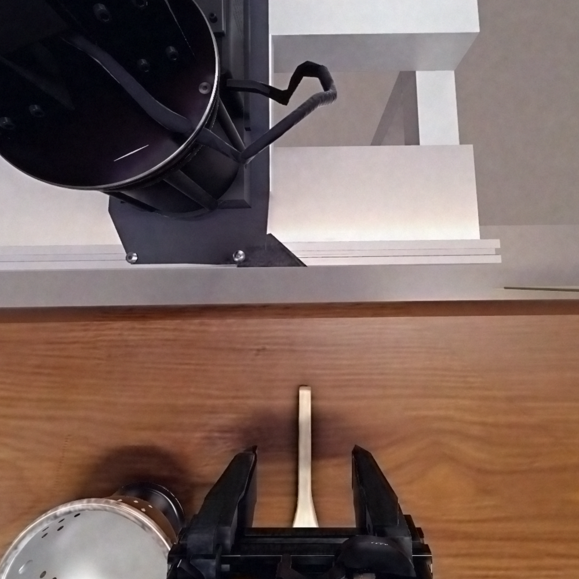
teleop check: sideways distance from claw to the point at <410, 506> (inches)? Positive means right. +2.6
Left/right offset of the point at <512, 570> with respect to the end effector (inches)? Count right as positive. +5.1
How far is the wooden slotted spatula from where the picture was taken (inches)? 6.1
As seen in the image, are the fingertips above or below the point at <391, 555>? above
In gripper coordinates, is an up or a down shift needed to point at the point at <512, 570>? down
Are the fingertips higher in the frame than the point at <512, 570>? yes
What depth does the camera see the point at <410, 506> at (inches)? 6.3
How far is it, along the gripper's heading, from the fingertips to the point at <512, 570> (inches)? 0.9
